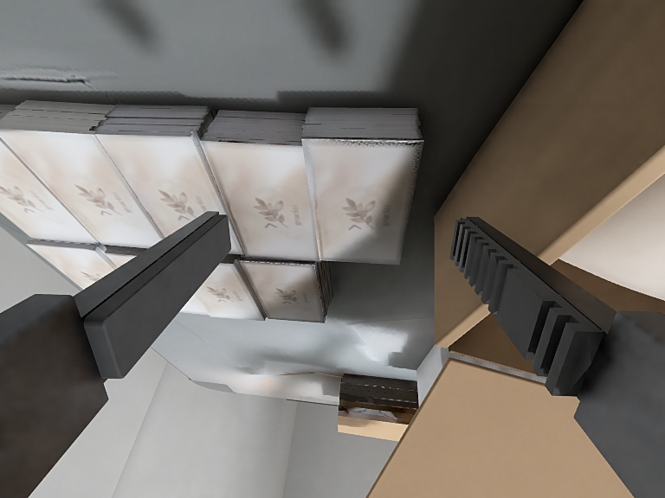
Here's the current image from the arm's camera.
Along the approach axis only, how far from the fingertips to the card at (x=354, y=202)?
The card at (x=354, y=202): 6.9 cm.
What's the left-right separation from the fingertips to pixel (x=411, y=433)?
3.7 cm right to line up with pixel (x=411, y=433).
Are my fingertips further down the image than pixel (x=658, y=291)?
No.
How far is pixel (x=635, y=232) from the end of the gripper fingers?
Pixel (x=635, y=232) is 11.3 cm away.
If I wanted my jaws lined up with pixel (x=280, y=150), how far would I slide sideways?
About 2.8 cm left.
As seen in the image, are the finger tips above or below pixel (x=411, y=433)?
The finger tips appear above pixel (x=411, y=433) in the image.
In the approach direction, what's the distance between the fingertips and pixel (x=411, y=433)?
Around 2.5 cm forward.
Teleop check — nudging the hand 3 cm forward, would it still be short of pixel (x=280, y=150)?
yes
